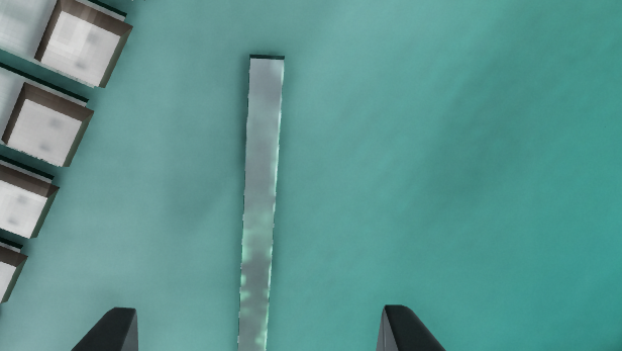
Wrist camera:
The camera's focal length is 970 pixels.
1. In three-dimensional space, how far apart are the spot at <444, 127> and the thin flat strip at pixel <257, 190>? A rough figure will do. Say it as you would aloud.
One inch.
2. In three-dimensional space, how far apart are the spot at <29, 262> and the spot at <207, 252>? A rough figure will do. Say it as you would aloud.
One inch.
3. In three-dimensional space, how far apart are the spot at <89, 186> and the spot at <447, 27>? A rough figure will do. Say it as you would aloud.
Two inches.
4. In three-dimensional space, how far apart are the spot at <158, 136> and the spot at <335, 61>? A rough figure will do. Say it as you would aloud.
One inch.
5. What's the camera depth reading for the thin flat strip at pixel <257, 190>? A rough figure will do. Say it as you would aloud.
Five inches.
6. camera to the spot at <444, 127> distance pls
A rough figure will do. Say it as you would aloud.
Five inches.
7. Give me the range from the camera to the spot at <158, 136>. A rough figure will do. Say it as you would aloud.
Five inches.
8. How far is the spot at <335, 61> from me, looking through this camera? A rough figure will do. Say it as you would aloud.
Four inches.
